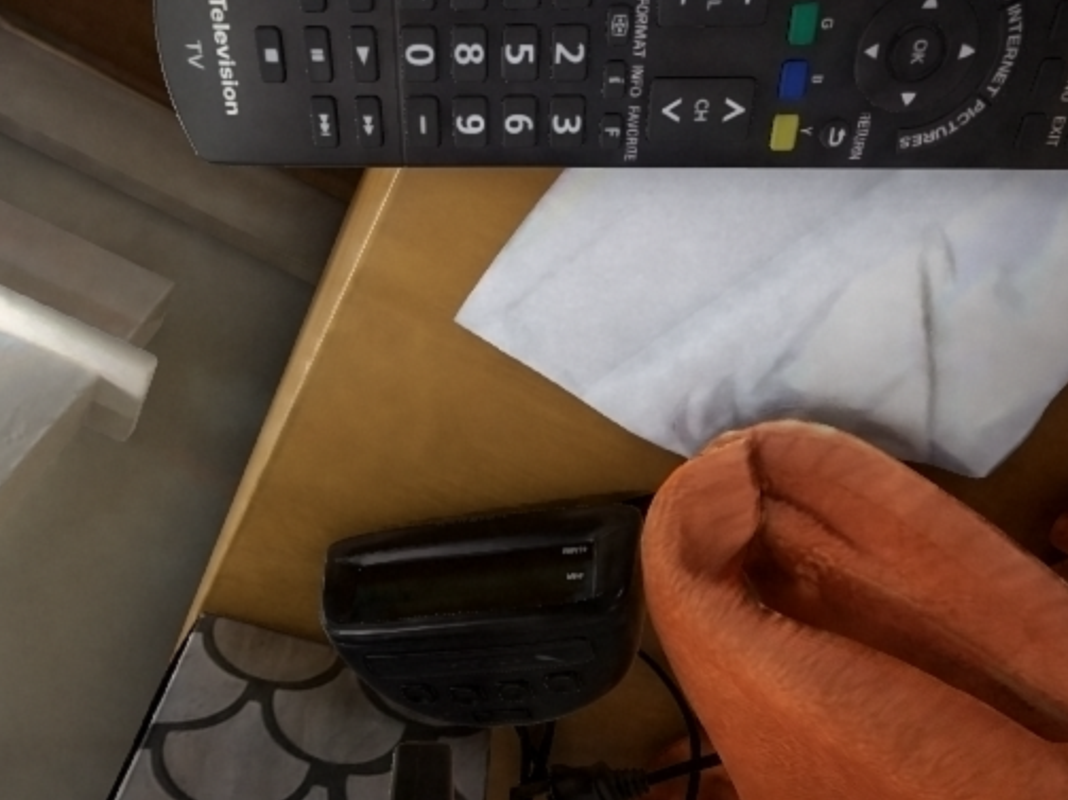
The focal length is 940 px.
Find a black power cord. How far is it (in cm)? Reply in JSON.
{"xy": [614, 788], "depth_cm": 33.4}
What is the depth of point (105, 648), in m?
0.509
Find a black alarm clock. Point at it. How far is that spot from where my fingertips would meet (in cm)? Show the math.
Where the fingertips would meet: at (424, 786), depth ≈ 17.6 cm
Black alarm clock: at (427, 588), depth ≈ 28.4 cm
Ahead = object depth - fingertip depth = 28.4 - 17.6 = 10.8 cm
Right of the fingertips ≈ -0.3 cm
Down from the fingertips ≈ -2.3 cm
Straight-line distance = sqrt(ahead^2 + right^2 + down^2) = sqrt(10.8^2 + (-0.3)^2 + (-2.3)^2) = 11.0 cm
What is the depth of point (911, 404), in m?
0.247
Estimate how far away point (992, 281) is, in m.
0.228
